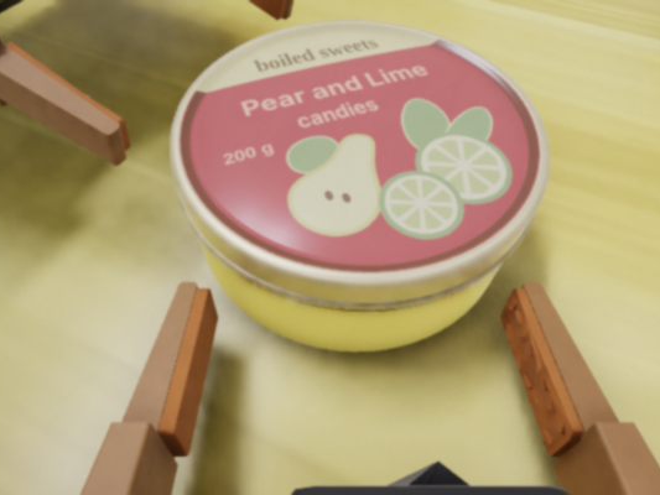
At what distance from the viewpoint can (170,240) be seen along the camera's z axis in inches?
5.48

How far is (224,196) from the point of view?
0.10 metres

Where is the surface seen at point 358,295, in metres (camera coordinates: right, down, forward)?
(0.006, 0.010, 0.091)

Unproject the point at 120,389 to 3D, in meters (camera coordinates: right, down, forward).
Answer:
(-0.054, 0.037, 0.113)

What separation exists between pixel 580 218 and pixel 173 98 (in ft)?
0.52

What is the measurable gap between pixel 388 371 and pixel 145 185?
4.04 inches

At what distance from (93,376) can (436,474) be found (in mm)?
104

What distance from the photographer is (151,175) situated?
154 millimetres

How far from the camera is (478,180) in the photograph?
0.10m

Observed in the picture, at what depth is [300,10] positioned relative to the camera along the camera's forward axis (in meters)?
0.21

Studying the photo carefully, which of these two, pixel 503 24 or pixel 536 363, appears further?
pixel 503 24

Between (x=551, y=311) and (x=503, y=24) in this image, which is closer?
(x=551, y=311)

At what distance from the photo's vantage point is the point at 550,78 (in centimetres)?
18.8

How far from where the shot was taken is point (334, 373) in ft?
0.38

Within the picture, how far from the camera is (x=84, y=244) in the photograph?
5.42 inches

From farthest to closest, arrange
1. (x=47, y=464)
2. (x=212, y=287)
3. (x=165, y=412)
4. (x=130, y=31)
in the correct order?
(x=130, y=31) → (x=212, y=287) → (x=47, y=464) → (x=165, y=412)
